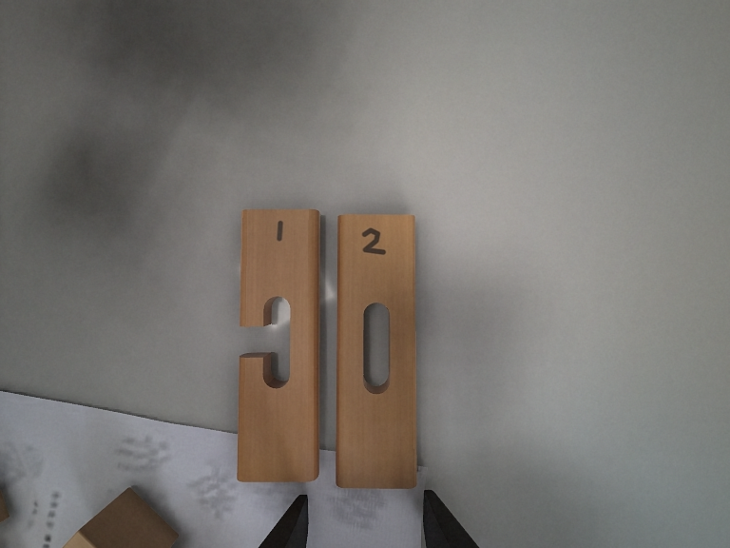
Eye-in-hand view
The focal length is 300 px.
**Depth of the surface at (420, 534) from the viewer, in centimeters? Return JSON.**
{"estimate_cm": 10.5}

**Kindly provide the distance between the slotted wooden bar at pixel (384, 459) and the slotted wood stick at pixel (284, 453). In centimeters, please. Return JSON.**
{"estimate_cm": 3.3}

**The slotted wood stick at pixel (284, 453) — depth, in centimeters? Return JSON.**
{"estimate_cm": 9.9}

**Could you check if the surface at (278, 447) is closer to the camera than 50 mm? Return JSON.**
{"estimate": false}

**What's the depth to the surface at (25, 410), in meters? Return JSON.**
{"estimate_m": 0.107}

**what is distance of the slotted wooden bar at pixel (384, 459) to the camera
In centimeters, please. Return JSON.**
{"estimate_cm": 9.8}

